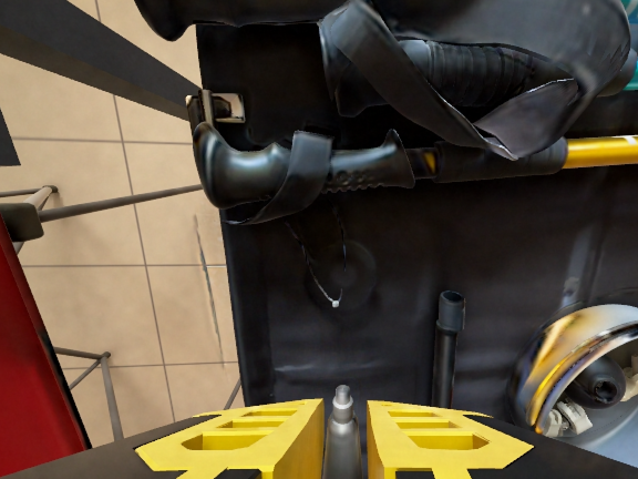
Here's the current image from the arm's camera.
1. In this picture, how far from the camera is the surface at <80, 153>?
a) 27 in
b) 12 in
a
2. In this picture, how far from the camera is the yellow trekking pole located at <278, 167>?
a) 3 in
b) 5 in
b
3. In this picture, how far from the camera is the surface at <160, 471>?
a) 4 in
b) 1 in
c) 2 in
b
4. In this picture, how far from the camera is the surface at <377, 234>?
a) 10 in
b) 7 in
b
